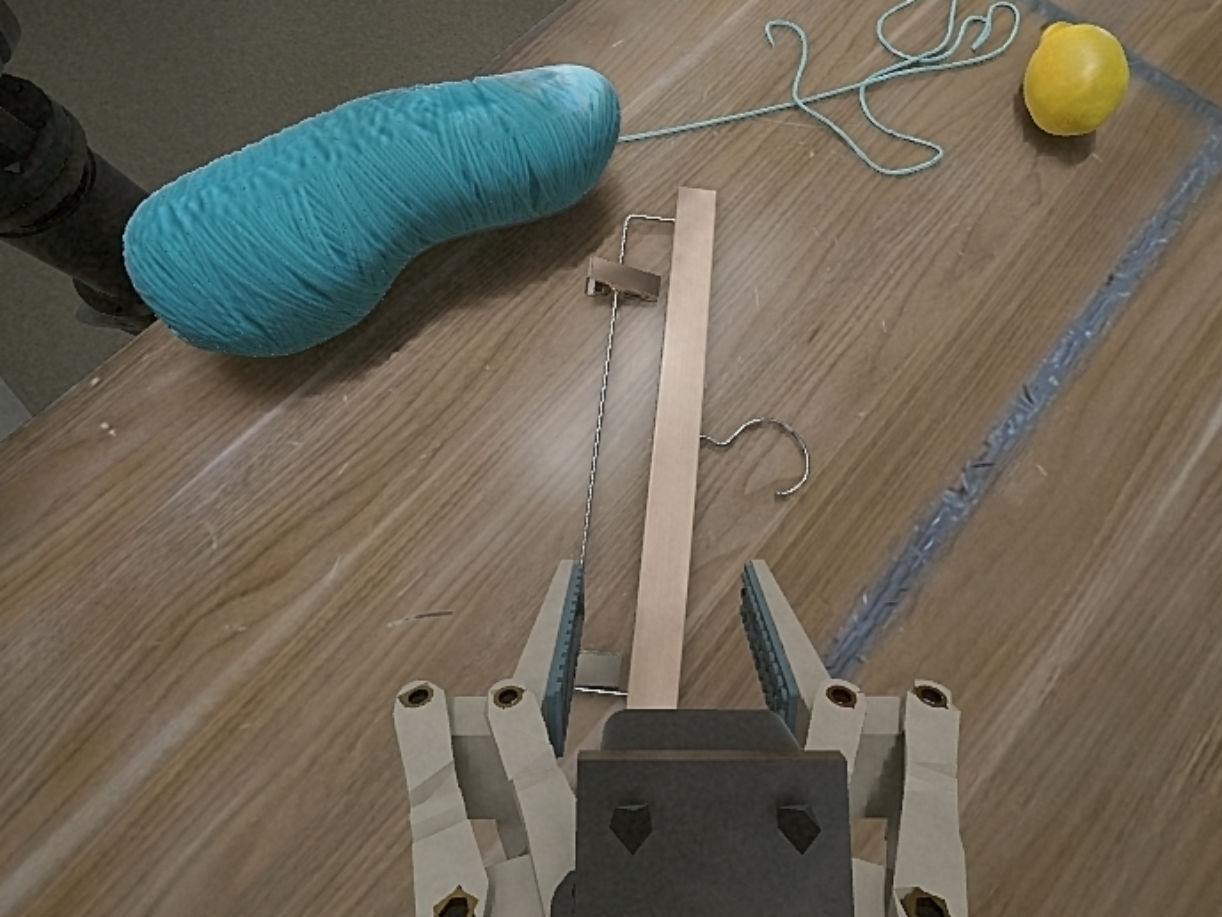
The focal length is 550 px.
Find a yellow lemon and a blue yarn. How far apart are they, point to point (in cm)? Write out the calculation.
Yellow lemon: pixel (1084, 96), depth ≈ 37.2 cm
Blue yarn: pixel (237, 231), depth ≈ 27.3 cm
Difference in the image plane ≈ 51.9 cm
Depth difference = 37.2 − 27.3 = 9.9 cm
Distance = √(difference in the image plane² + depth difference²) = √(51.9² + 9.9²) = 52.8 cm
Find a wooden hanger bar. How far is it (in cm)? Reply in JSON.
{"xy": [658, 610], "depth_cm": 31.2}
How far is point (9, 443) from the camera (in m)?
0.35
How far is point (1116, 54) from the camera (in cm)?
36.7
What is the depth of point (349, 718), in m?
0.31
